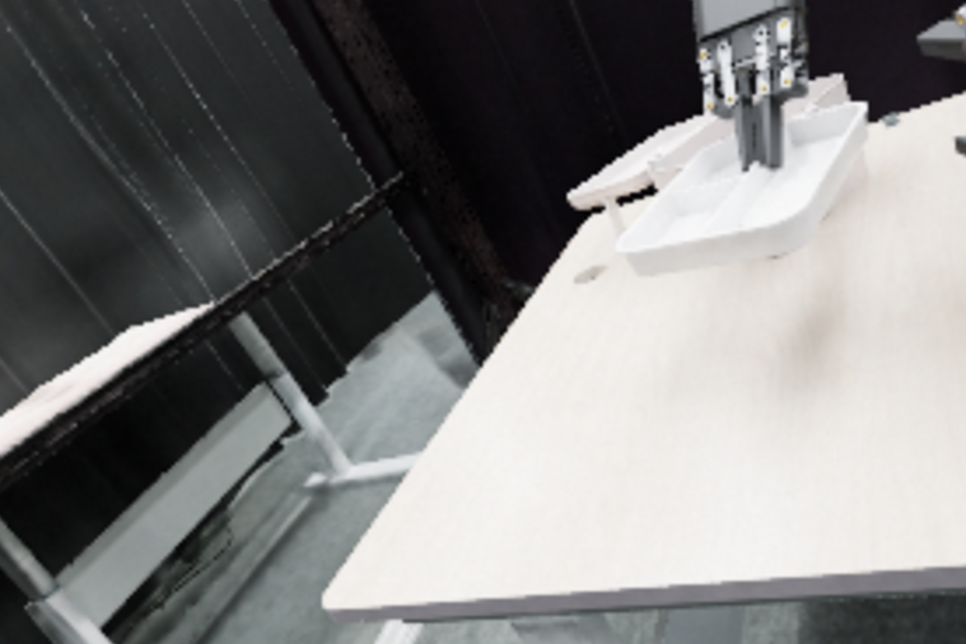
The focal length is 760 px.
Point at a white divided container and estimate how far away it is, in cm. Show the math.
Location: (754, 201)
Opposite edges: (623, 235), (849, 168)
Size in pixels = √((849 − 623)² + (235 − 168)²) = 236 px
Physical size ≈ 17.8 cm
Distance = focal length × physical size / size in pixels = 760 × 17.8 / 236 = 57.3 cm
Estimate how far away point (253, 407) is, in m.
2.11
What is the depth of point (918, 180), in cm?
83.6
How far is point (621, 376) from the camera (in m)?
0.74
